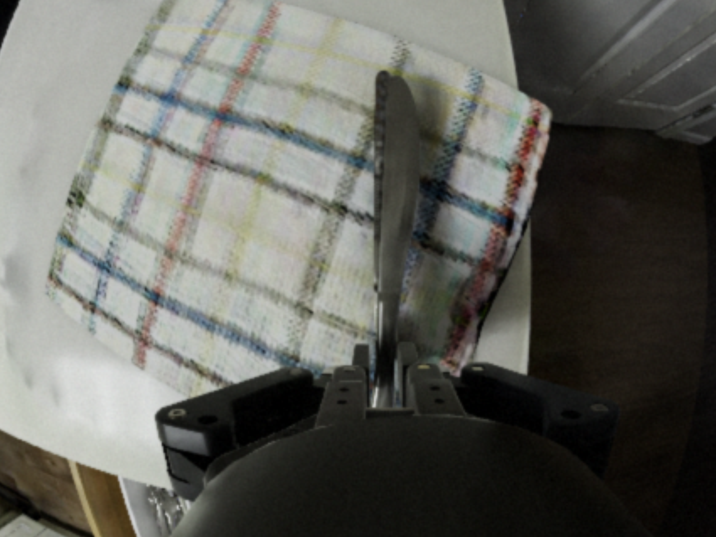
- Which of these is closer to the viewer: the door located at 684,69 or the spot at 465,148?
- The spot at 465,148
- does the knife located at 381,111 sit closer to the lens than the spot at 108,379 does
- Yes
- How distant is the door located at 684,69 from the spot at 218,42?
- 1034 mm
